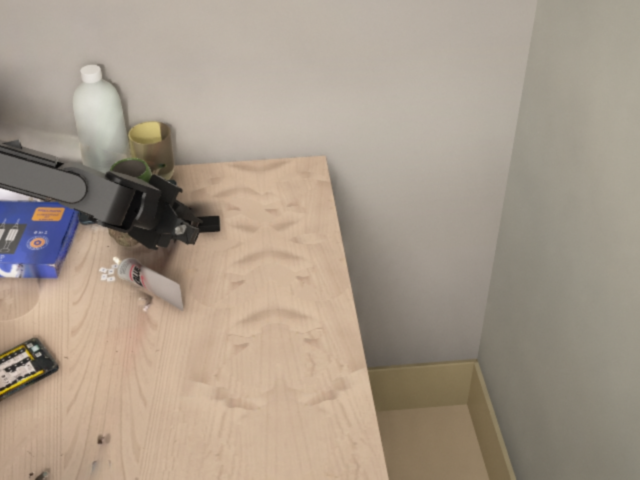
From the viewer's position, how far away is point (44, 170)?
1206mm

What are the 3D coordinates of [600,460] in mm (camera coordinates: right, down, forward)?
(413, 325, 1323)

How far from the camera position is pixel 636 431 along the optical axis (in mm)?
1190

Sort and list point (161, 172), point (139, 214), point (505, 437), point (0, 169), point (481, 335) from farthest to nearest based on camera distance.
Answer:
1. point (481, 335)
2. point (505, 437)
3. point (161, 172)
4. point (139, 214)
5. point (0, 169)

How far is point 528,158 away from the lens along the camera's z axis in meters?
1.553

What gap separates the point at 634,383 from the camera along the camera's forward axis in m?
1.185

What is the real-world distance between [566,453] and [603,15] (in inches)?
27.68

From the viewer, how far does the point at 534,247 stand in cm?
155.5

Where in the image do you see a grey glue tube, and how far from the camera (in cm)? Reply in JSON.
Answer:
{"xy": [173, 297], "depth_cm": 128.8}

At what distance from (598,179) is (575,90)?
149mm

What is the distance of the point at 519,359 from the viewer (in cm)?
169.0

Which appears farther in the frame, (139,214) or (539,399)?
(539,399)

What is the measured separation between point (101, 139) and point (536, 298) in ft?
2.592

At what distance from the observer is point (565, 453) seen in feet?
4.830

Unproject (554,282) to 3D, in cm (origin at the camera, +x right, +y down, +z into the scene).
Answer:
(38.3, 7.0, 146.6)

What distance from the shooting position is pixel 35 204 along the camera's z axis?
1445 mm

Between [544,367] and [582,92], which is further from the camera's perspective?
[544,367]

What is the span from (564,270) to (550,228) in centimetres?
8.5
